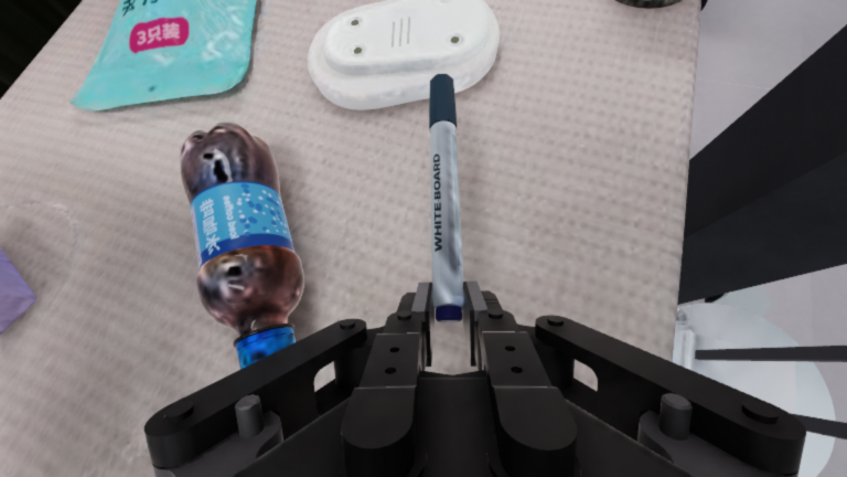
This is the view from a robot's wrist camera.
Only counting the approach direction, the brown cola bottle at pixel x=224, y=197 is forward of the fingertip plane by 4.0cm.
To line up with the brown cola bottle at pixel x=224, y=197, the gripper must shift left.
